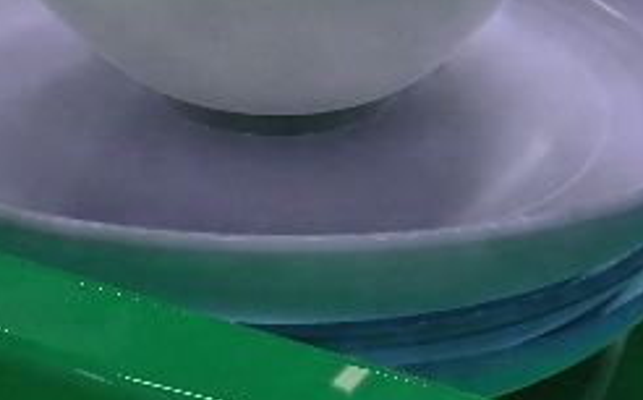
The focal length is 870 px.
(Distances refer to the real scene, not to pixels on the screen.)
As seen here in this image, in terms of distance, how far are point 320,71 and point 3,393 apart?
0.283ft

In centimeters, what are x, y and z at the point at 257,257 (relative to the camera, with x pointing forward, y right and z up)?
(10.0, -0.7, -0.6)

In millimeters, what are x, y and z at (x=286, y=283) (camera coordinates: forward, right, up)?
(104, -4, -10)

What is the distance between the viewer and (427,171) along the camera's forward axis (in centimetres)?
16.3

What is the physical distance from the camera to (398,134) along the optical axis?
17.5 centimetres

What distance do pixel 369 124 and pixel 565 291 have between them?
65mm

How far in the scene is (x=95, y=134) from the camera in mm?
173

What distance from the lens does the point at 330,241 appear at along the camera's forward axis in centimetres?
10.0

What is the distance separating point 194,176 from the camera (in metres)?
0.16

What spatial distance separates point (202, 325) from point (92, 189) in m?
0.09

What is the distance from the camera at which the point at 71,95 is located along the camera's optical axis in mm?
187

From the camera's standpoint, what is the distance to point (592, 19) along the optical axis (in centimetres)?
22.1

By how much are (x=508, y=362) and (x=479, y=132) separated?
0.07 meters

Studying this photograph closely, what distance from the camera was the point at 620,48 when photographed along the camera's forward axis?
20.7 cm

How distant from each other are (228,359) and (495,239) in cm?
4.3

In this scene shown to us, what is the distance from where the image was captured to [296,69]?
5.64 inches

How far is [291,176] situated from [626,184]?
0.203 ft

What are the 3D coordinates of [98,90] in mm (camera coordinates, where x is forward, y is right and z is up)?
(189, -47, 24)
